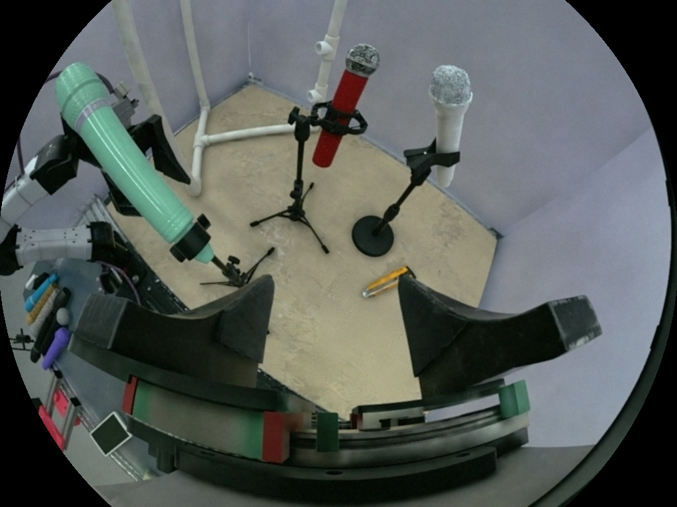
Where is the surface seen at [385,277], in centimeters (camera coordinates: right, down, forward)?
(11.1, 5.7, 54.9)

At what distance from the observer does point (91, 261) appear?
0.31 metres

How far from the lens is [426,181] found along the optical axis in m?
0.70

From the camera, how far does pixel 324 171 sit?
0.63 meters

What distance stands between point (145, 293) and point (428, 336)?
0.62m

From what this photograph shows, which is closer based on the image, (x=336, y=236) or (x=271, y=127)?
(x=336, y=236)

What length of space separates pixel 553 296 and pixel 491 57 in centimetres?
54.7

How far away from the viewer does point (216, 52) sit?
0.52 m

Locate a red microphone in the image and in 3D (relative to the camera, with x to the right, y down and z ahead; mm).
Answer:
(349, 86), at (16, -240, 277)

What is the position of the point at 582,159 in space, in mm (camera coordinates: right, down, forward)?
(614, -237, 322)

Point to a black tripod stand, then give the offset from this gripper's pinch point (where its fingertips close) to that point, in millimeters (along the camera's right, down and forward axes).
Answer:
(340, 128), offset (5, -196, 166)

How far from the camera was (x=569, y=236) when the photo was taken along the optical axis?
14.32 inches

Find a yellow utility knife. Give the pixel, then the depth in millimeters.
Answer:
[382,286], 544 millimeters

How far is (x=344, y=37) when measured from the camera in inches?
17.99

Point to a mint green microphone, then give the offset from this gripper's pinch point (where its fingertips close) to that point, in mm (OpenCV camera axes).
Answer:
(155, 189), offset (-135, -60, -13)

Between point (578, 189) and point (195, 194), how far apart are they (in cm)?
101.7

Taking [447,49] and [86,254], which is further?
[447,49]

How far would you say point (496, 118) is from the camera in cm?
42.7

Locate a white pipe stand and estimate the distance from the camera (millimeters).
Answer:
(143,86), 208 millimeters

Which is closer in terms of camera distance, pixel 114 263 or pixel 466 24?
pixel 466 24

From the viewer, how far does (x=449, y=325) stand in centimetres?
8.1

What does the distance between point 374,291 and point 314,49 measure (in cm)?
73.9
